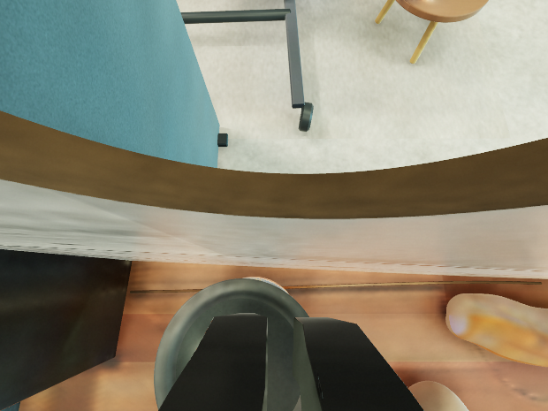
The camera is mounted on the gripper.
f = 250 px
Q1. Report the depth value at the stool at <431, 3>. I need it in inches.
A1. roughly 28 inches

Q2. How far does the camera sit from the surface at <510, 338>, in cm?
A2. roughly 15 centimeters

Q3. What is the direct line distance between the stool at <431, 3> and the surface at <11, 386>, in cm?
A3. roughly 103 centimeters

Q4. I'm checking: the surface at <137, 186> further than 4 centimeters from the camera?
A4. nope

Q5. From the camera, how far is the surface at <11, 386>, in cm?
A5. roughly 10 centimeters

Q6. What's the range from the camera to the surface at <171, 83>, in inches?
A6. roughly 16 inches

